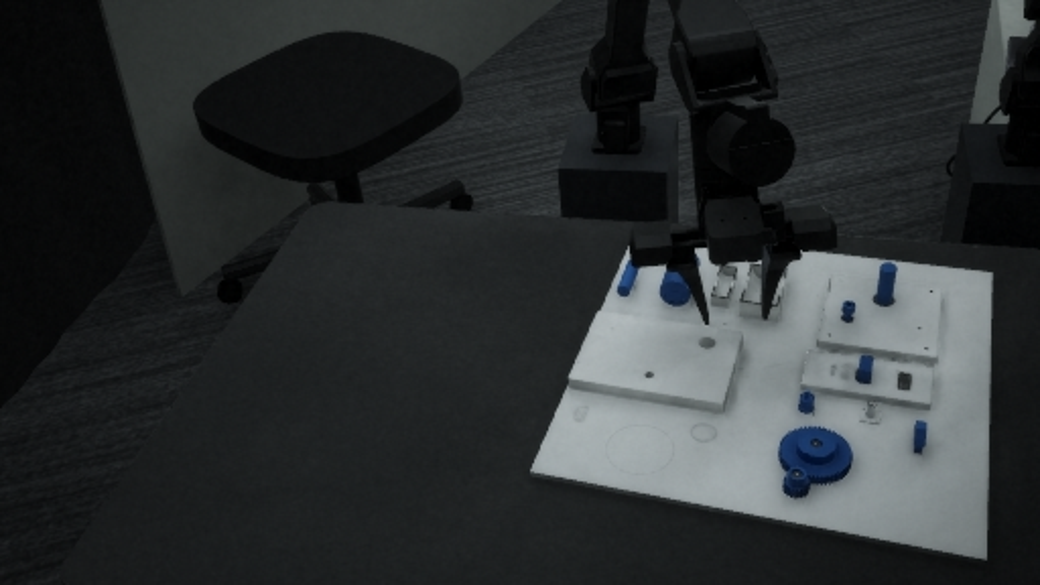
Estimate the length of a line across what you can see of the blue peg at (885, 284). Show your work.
True span ≈ 4.5 cm
Edges: (882, 304), (889, 262)
Apparent span = √((889 - 882)² + (304 - 262)²) = 43 px
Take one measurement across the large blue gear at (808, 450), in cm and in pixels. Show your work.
True span ≈ 6.3 cm
Edges: (782, 440), (850, 468)
Apparent span = √((850 - 782)² + (468 - 440)²) = 74 px
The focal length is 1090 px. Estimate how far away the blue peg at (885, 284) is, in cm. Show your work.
Depth = focal length · true span / apparent span = 1090 · 4.5 / 43 = 114.1 cm
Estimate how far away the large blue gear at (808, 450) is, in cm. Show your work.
Depth = focal length · true span / apparent span = 1090 · 6.3 / 74 = 92.8 cm
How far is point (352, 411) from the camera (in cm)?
107.9
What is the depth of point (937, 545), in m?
0.882
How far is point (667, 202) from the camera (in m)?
1.399
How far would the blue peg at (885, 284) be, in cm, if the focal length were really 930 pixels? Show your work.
Depth = focal length · true span / apparent span = 930 · 4.5 / 43 = 97.3 cm
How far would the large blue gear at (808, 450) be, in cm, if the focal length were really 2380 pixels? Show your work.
Depth = focal length · true span / apparent span = 2380 · 6.3 / 74 = 202.6 cm
